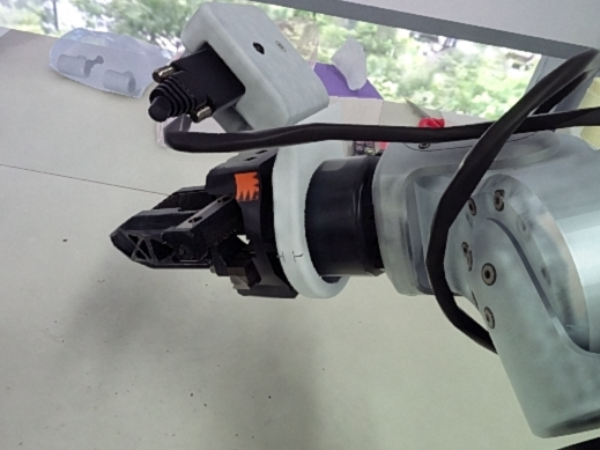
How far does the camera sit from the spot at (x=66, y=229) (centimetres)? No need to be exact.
42 cm

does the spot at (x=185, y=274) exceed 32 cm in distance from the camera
Yes

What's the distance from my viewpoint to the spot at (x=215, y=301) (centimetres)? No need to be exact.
39 cm

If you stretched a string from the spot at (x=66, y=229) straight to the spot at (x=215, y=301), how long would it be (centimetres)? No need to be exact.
15 cm

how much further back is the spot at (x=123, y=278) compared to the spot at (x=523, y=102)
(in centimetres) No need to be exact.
27 cm

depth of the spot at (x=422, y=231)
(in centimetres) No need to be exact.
18 cm

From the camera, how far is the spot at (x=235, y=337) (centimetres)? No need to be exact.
36 cm

